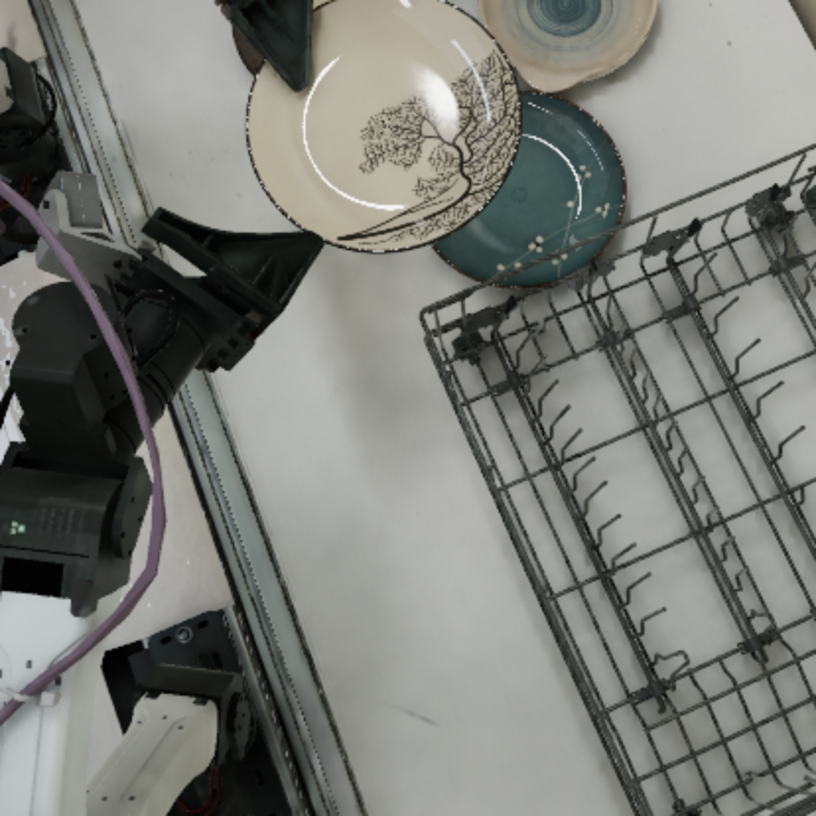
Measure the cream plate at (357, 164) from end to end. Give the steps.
Real span ≈ 21.5 cm
Endpoints: (287, 219), (482, 24)
Span in the image = √((482 - 287)² + (219 - 24)²) = 276 px
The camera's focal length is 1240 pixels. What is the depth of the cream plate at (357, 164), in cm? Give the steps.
Depth = focal length · real span / span in the image = 1240 · 21.5 / 276 = 96.6 cm
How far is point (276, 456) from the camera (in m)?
1.21
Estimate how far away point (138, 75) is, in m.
1.32
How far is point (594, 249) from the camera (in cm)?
122.6
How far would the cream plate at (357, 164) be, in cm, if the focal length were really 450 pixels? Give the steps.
Depth = focal length · real span / span in the image = 450 · 21.5 / 276 = 35.1 cm
